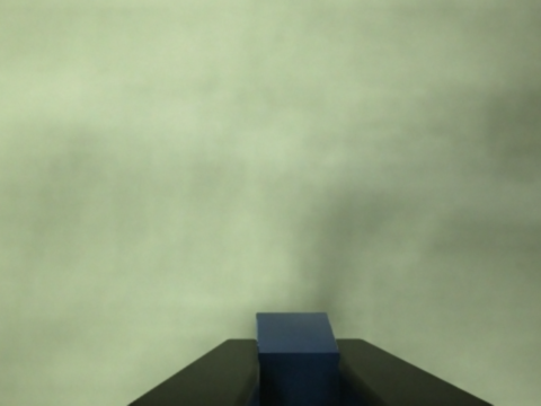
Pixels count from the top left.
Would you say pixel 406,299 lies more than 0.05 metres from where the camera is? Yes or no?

yes

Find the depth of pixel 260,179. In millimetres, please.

113 millimetres or so.

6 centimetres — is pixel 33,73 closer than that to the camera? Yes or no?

no

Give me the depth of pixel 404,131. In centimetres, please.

It's 11.5 centimetres away.

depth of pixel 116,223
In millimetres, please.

It's roughly 110 millimetres from the lens.

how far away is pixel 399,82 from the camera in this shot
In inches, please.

I'd estimate 4.6 inches.

